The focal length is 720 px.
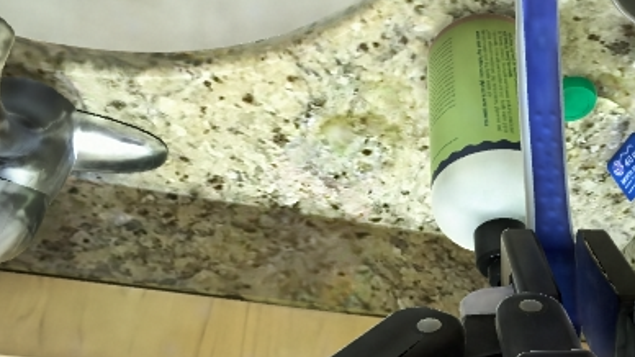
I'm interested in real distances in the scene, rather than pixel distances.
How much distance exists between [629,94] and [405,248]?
0.203 meters

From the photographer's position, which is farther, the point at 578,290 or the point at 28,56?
the point at 28,56

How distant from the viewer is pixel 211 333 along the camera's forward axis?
47.5 cm

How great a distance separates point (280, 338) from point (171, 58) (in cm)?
19.0

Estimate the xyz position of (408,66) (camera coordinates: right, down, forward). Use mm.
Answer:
(55, -67, 428)

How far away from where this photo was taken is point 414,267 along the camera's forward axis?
0.534 metres

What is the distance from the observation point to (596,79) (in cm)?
42.1

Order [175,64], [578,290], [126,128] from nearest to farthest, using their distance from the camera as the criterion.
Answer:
1. [578,290]
2. [175,64]
3. [126,128]

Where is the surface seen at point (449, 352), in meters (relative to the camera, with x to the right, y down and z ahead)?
(0.021, 0.028, 0.112)

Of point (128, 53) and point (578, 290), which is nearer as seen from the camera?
point (578, 290)

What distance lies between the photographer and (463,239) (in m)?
0.344

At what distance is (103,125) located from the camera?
481mm

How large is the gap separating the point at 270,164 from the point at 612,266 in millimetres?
381

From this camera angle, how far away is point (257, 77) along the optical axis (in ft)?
1.465

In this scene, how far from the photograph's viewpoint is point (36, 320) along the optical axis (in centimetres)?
46.4

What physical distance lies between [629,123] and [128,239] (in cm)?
34.3

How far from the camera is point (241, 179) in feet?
1.714
